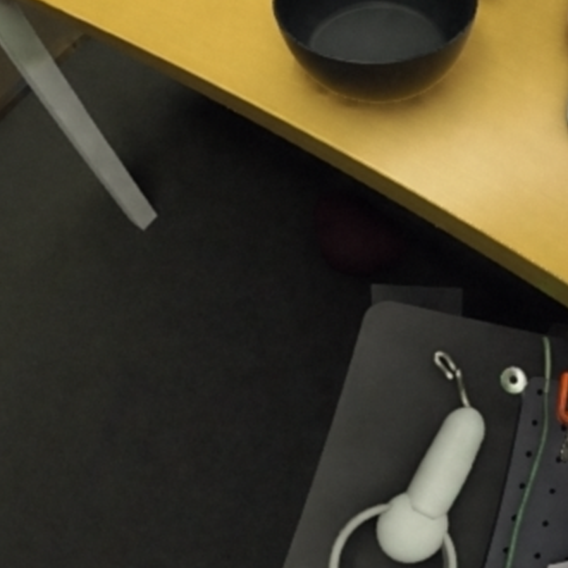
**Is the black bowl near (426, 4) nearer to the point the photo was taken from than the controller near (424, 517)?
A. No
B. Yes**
A

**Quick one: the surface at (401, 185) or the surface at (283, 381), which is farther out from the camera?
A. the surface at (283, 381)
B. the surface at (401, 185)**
A

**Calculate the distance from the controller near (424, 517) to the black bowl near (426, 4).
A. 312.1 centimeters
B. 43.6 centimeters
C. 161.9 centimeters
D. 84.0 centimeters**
B

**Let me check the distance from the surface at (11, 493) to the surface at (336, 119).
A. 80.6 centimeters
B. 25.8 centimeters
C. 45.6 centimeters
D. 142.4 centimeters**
D

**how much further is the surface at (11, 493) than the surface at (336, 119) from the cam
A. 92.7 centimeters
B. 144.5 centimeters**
A

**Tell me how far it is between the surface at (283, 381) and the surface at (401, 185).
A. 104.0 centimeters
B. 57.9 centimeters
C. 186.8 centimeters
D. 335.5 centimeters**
A

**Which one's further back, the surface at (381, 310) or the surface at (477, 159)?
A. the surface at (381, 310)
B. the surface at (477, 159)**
A

